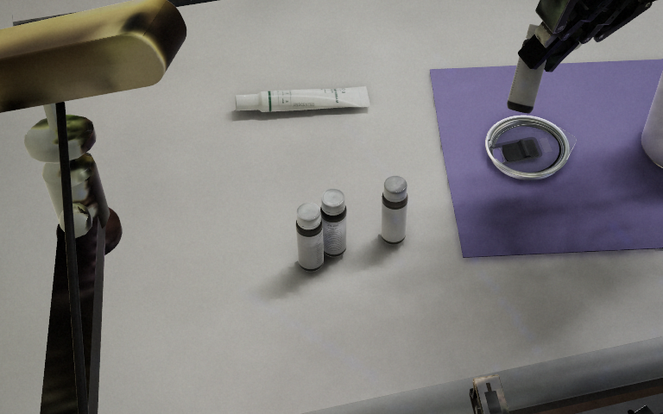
Query: Check whether the distance from the camera to the white tube seen at column 293, row 100 exceeds 0.5 m. Reply YES or NO.
Result: YES
Query: how much deeper in the frame is point column 257, row 123 than the bottle seen at column 525, row 78
Use m.
Result: 0.176 m
Query: For point column 224, row 400 and point column 356, row 20, which is farther from the camera?
Result: point column 356, row 20
Query: Camera distance of point column 3, row 97 (m)?
Result: 0.506 m
Query: Estimate the real-world distance between the bottle seen at column 525, row 78 and the white tube seen at column 293, row 100. Use m.
Result: 0.273 m
Query: What's the camera depth reading for point column 150, row 388 (m)?
Result: 0.859 m
Query: In this picture, how far from the camera is point column 435, row 279 (m)?
Result: 0.928 m
Query: Guess how far point column 412, row 373 is from the lens. Use m.
Result: 0.864 m
